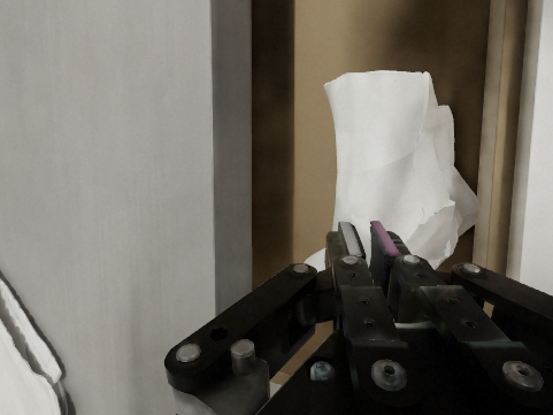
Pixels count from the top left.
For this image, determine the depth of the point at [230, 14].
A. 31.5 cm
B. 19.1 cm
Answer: B
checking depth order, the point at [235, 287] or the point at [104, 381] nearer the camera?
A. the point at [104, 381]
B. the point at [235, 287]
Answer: B
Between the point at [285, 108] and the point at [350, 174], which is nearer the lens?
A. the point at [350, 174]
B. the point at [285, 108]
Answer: A
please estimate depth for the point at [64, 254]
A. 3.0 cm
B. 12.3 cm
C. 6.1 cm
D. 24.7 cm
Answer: D
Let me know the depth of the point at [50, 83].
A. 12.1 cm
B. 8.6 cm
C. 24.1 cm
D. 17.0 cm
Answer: C
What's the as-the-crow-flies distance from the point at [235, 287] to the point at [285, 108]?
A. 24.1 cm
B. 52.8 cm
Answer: A
